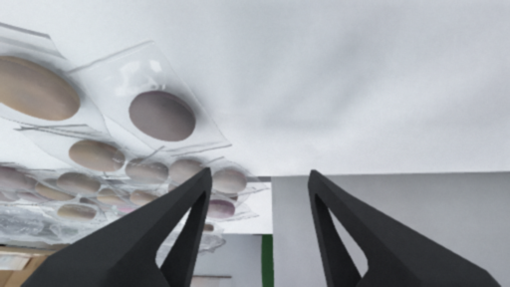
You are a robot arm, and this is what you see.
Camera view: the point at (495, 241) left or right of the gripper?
right
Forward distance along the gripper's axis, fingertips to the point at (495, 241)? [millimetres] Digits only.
7
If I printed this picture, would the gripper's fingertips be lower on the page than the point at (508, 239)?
no
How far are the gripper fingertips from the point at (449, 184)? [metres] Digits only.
0.220
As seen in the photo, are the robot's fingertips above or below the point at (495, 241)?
above
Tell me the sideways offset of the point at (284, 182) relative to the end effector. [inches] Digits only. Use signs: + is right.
1.2
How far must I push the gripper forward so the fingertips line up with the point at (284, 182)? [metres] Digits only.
0.067
